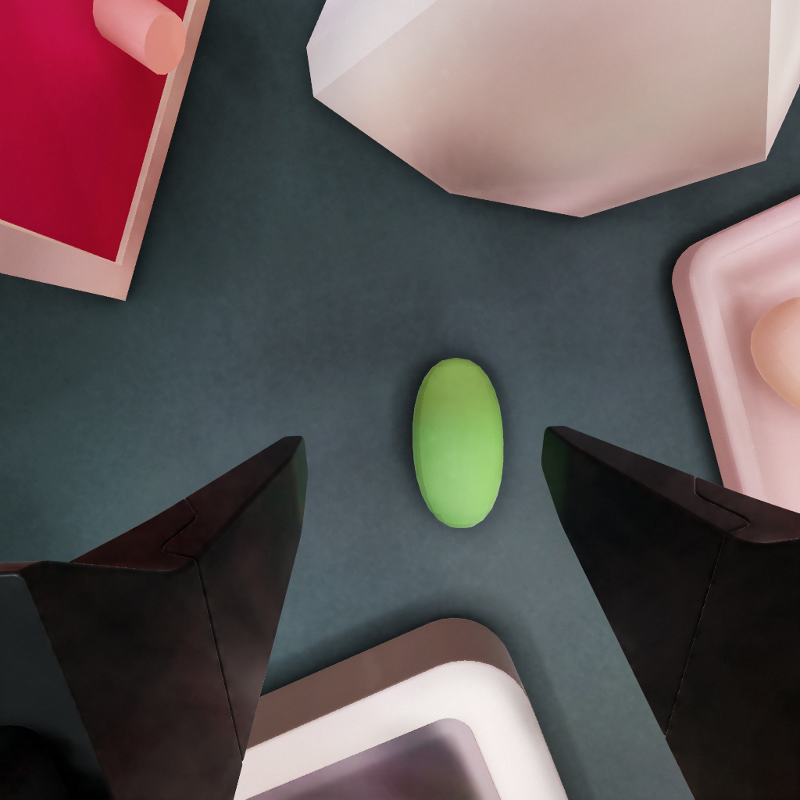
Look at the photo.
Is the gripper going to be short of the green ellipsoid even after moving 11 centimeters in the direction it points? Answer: Nope.
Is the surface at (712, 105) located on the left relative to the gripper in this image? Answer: Nope.
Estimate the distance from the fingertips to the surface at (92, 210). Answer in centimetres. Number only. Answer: 13
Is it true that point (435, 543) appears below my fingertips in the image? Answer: Yep.
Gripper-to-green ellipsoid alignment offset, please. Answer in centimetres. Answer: 2 to the right / 4 down
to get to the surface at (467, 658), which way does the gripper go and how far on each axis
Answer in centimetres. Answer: 2 to the right / 9 down / 2 forward
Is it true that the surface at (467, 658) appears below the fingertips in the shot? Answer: Yep.
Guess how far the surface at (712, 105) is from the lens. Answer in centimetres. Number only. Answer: 11
